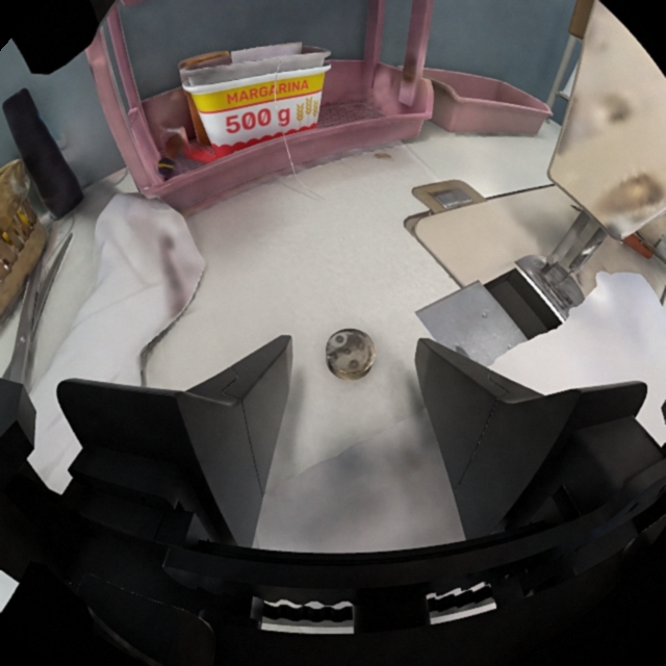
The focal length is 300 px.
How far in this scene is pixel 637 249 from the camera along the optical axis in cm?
20.0

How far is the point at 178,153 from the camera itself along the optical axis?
0.215m

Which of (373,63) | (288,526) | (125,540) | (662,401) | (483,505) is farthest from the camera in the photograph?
(373,63)

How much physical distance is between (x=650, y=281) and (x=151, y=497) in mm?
398

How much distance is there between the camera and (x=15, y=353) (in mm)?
120

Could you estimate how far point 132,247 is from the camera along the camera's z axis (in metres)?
0.154

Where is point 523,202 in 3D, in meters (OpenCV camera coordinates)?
(0.171, -0.117, 0.215)

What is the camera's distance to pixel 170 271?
154 mm

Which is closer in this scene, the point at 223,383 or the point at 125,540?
the point at 125,540

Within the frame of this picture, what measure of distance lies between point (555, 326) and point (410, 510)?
146 millimetres

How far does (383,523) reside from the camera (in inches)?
3.91

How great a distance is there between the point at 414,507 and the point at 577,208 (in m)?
0.305

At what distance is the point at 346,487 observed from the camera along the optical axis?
0.350 feet

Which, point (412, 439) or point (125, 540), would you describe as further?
point (412, 439)

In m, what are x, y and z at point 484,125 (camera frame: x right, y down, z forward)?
(0.190, -0.261, 0.282)

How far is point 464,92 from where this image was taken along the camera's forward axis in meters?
0.328

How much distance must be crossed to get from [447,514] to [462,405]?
0.060 m
